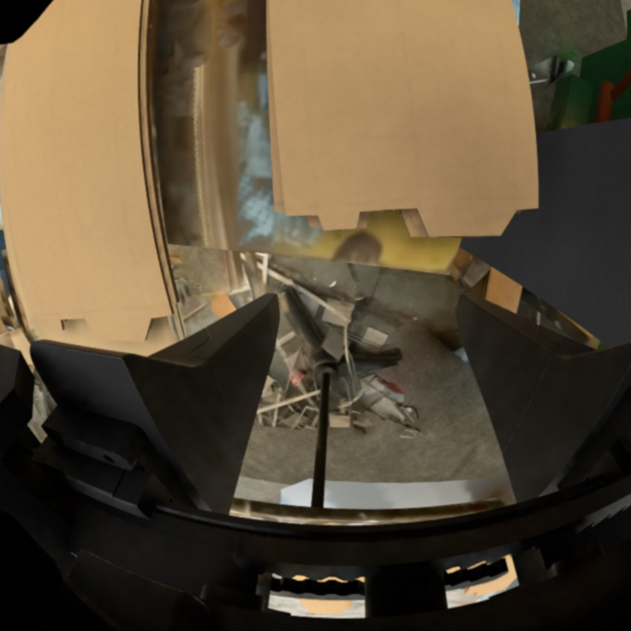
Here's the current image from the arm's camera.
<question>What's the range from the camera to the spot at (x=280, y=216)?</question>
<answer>about 15.5 cm</answer>
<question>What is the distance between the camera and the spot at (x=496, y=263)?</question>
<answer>about 29.2 cm</answer>
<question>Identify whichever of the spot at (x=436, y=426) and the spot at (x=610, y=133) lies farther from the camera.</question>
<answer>the spot at (x=436, y=426)</answer>
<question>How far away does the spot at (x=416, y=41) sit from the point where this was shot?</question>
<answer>about 9.2 cm</answer>
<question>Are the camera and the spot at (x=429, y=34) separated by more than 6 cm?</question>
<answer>yes</answer>
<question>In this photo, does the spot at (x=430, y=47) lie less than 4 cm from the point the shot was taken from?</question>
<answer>no</answer>
